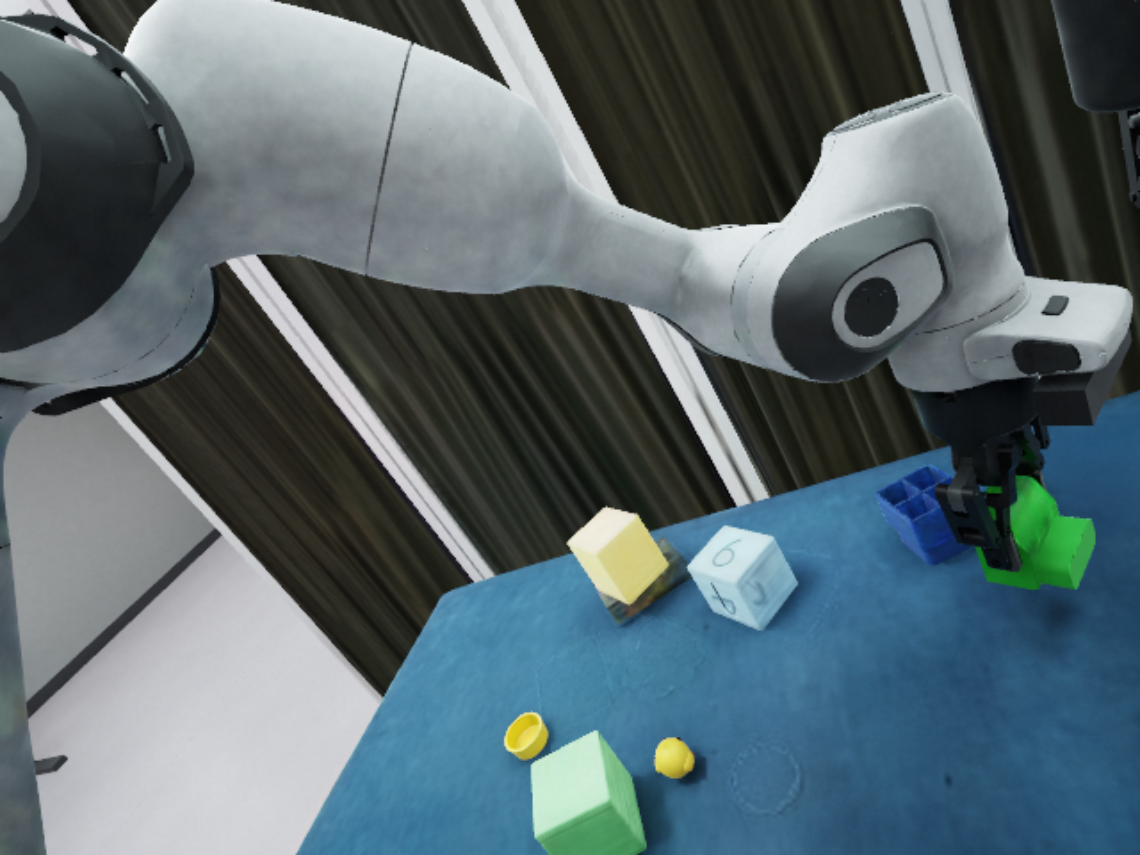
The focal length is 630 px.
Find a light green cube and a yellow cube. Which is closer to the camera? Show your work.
Light green cube: at (579, 806), depth ≈ 50.4 cm
Yellow cube: at (635, 563), depth ≈ 73.9 cm
Comparison: 50.4 < 73.9
Closer: light green cube
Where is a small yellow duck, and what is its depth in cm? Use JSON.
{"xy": [670, 763], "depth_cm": 54.4}
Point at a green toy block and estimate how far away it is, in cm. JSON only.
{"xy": [1048, 540], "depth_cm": 47.5}
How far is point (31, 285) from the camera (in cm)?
18.8
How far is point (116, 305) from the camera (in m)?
0.23
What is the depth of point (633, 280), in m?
0.43
